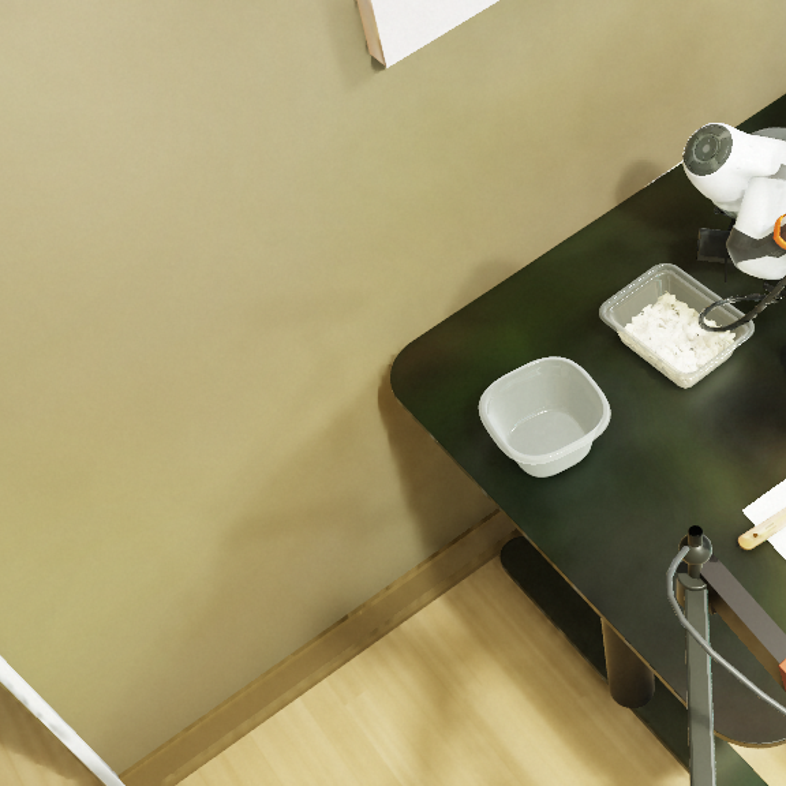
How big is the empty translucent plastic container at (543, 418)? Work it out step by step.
Physical span ≈ 16.3 cm
Edges: (500, 448), (593, 379)
Span in pixels = √((593 − 500)² + (448 − 379)²) = 116 px
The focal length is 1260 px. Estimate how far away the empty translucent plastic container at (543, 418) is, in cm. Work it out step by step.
Depth = focal length × physical span / span in pixels = 1260 × 16.3 / 116 = 177.1 cm
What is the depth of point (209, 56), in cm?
142.0
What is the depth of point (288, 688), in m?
2.36
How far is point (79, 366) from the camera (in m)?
1.59
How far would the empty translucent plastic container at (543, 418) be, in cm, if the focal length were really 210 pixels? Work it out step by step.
Depth = focal length × physical span / span in pixels = 210 × 16.3 / 116 = 29.5 cm
